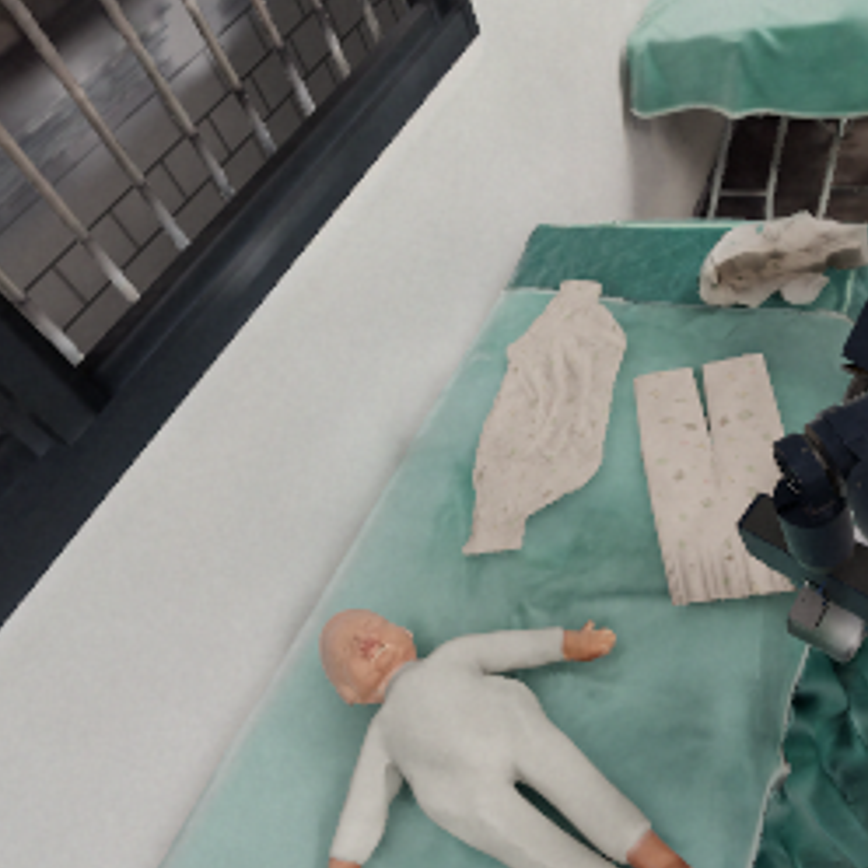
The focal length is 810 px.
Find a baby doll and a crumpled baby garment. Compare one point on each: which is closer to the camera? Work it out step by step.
Baby doll: at (456, 698), depth ≈ 88.1 cm
Crumpled baby garment: at (761, 260), depth ≈ 123.6 cm
Compare the depths: 88.1 < 123.6
Closer to the camera: baby doll
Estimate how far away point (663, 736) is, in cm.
89.2
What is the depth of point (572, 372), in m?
1.27
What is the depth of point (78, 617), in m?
0.85
